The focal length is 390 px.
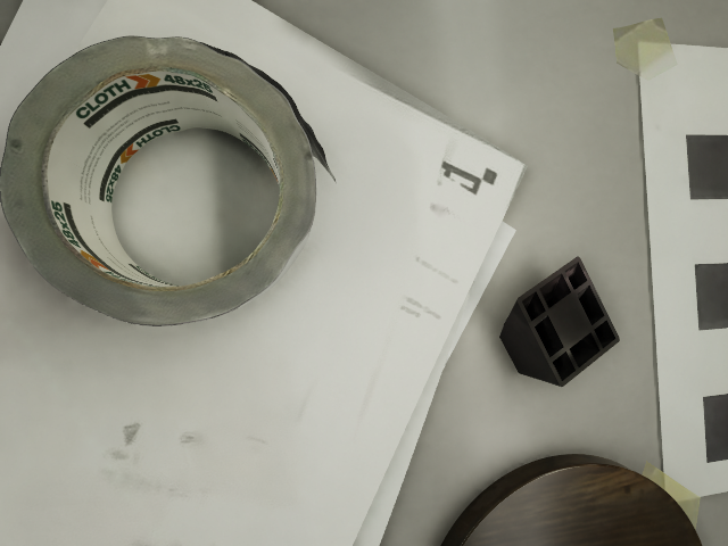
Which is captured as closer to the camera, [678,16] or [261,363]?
[261,363]

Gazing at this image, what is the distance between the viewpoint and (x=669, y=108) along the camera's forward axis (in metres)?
0.24

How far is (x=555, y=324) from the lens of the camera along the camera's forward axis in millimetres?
194

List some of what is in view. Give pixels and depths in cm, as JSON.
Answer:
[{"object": "grey tape roll", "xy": [76, 112], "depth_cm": 13.2}, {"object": "paper sheet", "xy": [377, 530], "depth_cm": 19.6}]

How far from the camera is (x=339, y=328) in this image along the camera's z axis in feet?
0.63

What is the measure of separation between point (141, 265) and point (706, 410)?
0.33 metres

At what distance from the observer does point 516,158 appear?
221mm

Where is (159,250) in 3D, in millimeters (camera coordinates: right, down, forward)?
(-94, -10, 179)

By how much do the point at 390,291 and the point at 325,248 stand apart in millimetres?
39

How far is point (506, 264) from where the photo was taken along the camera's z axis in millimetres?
218

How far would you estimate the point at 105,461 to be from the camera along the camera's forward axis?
0.17 m

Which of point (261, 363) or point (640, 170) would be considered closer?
point (261, 363)

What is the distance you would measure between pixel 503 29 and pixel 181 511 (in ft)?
0.98

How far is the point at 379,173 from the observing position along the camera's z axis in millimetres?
199

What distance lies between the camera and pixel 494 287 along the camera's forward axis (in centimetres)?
21.6

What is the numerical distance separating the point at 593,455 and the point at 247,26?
293 mm

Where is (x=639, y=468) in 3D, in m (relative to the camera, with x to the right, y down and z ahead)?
(0.164, 0.116, 0.230)

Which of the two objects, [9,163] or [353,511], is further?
[353,511]
